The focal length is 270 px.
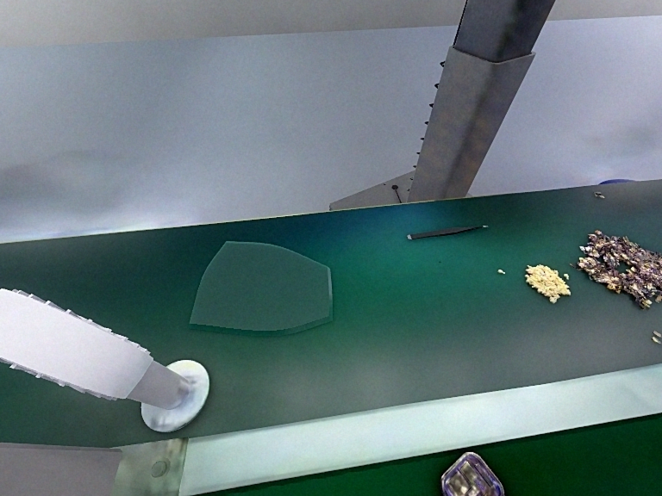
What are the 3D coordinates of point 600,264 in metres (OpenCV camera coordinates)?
(0.376, 0.023, 0.373)

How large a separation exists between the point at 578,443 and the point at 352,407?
23.1 centimetres

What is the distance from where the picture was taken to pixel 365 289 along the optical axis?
0.362 metres

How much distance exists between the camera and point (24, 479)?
171 mm

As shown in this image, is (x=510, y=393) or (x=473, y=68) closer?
(x=510, y=393)

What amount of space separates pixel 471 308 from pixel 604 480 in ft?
0.609

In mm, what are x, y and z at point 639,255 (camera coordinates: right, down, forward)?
(440, 10, 382)

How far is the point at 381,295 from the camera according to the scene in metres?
0.356

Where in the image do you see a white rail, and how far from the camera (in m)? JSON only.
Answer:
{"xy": [334, 437], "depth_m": 0.260}

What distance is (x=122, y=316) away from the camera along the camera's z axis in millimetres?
342

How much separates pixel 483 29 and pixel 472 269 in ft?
1.711

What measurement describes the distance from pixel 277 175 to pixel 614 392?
1752mm

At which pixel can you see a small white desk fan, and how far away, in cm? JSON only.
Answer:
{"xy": [165, 400], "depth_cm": 24.9}

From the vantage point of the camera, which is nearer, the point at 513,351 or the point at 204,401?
the point at 204,401

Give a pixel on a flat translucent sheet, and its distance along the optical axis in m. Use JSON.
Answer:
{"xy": [278, 285], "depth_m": 0.357}

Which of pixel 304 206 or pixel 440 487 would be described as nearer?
pixel 440 487

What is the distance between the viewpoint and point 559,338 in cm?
31.7

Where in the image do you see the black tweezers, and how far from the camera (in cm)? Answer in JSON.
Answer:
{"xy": [439, 232], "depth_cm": 41.7}

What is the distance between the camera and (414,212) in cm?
45.4

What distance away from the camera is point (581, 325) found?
1.074 feet

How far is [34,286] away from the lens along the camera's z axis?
0.372 meters
